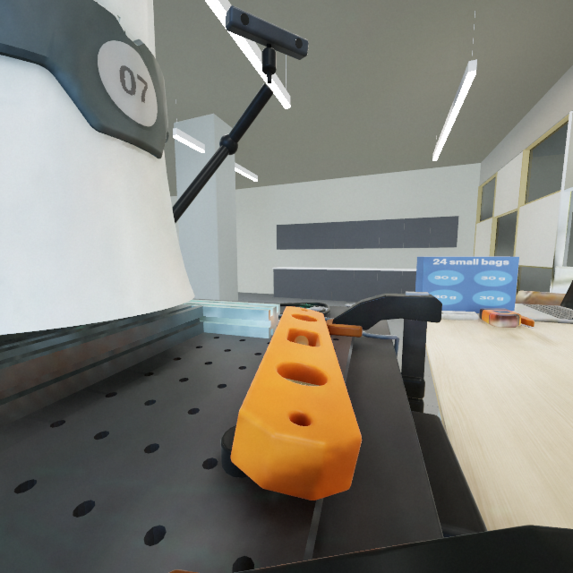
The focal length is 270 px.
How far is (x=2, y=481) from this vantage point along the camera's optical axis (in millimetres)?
87

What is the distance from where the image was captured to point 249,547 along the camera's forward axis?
0.067 m

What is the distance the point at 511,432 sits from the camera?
31.7cm

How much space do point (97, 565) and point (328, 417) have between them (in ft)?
0.216

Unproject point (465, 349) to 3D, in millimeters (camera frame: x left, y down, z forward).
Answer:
(-395, 140, 594)

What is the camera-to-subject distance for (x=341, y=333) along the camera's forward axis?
0.238m

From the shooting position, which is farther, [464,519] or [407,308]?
[407,308]

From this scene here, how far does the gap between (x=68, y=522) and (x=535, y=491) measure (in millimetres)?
348

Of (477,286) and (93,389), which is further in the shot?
(477,286)

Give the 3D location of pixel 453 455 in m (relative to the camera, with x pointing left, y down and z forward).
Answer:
(-0.087, 0.088, 0.140)

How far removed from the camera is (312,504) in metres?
0.079

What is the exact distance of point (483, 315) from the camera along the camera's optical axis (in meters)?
0.838

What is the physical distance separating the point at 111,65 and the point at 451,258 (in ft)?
3.469

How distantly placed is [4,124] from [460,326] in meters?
0.937

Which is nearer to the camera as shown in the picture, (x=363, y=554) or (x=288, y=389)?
(x=363, y=554)

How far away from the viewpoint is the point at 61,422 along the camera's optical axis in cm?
11.9

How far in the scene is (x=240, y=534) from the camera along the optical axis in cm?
7.0

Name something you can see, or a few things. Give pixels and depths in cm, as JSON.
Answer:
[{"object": "spirit level", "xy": [294, 431], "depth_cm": 7.2}]
